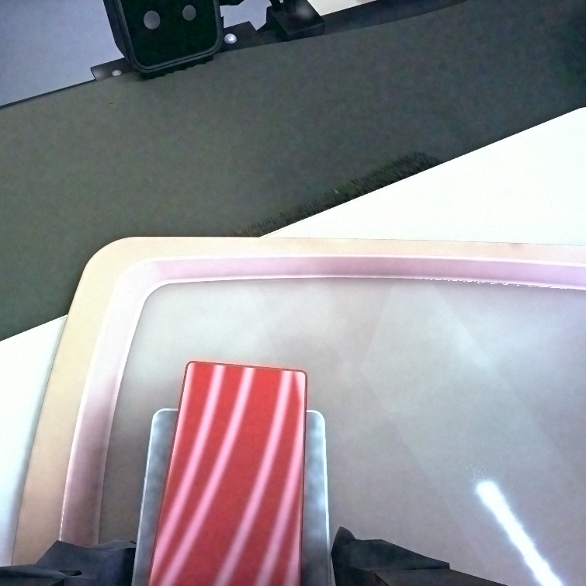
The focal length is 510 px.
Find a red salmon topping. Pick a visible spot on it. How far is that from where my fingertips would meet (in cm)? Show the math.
Where the fingertips would meet: pixel (234, 553), depth ≈ 10.4 cm
Red salmon topping: pixel (227, 549), depth ≈ 8.3 cm
Forward = object depth - fingertip depth = 8.3 - 10.4 = -2.1 cm
Right of the fingertips ≈ 0.0 cm
Down from the fingertips ≈ -1.1 cm
Total distance = sqrt(forward^2 + right^2 + down^2) = sqrt((-2.1)^2 + 0.0^2 + (-1.1)^2) = 2.4 cm
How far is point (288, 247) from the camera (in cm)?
17.6
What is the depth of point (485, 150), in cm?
21.6
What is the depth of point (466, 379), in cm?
16.6
